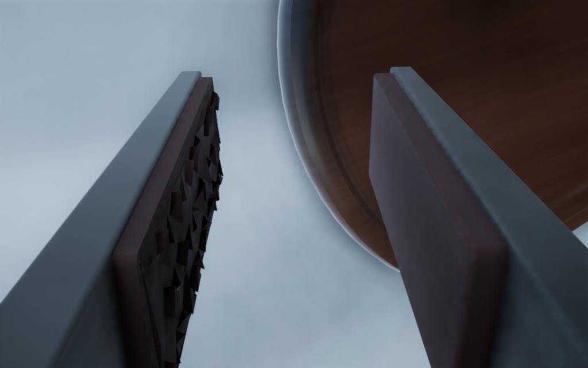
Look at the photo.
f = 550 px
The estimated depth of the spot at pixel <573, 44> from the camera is 17.3 centimetres.
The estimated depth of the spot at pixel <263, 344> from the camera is 17.0 centimetres.
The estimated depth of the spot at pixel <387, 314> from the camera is 18.5 centimetres.
